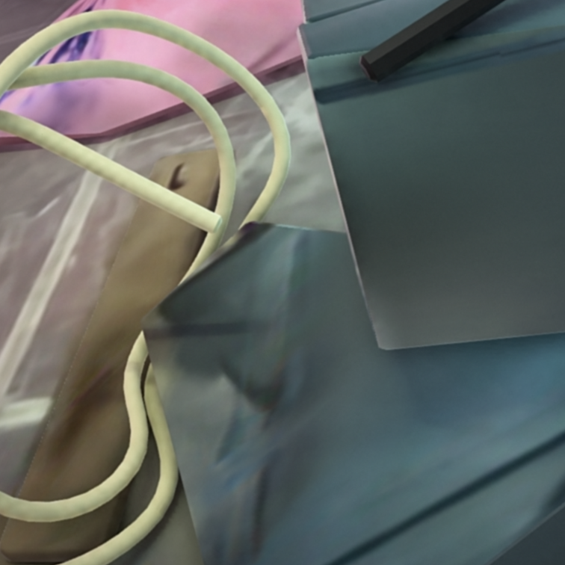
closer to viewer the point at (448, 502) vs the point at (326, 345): the point at (448, 502)
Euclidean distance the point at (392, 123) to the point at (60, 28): 0.078 m
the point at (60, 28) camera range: 0.177 m
